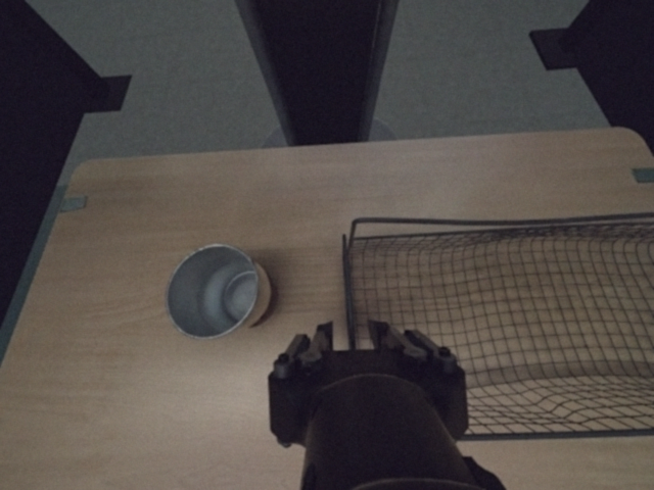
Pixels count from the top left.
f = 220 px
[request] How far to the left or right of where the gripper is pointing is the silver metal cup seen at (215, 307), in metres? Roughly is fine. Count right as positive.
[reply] -0.14
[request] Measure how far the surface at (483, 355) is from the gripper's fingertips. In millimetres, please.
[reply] 143
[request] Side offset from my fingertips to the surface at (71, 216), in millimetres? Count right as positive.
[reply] -377
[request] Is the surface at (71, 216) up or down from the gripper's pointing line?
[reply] up
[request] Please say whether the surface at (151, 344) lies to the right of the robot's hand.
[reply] no
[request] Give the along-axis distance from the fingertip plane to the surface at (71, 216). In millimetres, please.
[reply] 67
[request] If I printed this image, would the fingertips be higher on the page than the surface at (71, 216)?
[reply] no
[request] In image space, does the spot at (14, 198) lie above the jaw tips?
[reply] yes
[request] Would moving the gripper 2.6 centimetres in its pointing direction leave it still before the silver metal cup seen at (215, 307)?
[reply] no
